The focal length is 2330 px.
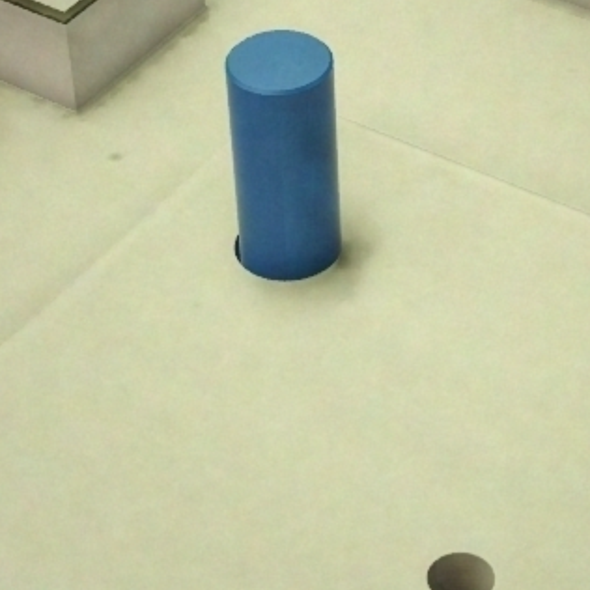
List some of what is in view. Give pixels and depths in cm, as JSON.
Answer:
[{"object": "blue cylinder", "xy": [260, 83], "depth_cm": 33.8}]

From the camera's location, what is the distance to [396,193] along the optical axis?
37.5 centimetres

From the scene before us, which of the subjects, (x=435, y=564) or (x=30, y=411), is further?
(x=30, y=411)

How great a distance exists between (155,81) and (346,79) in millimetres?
35

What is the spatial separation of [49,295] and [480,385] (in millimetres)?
79

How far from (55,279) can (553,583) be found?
0.110m

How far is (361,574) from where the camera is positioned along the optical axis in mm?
315

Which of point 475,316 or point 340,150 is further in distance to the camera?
point 340,150

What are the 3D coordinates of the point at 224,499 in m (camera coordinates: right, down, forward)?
(-0.010, 0.029, 0.327)

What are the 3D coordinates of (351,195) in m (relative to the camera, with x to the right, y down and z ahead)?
(0.009, -0.016, 0.375)

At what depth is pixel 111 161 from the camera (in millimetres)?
406

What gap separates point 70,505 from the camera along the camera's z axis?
0.327m

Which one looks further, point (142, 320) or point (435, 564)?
point (142, 320)

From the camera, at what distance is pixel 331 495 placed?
32.6 cm

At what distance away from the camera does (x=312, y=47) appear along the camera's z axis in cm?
34.4

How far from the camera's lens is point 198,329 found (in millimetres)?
353

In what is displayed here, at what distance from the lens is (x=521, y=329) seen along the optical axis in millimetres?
350

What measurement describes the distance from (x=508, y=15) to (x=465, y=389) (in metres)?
0.114
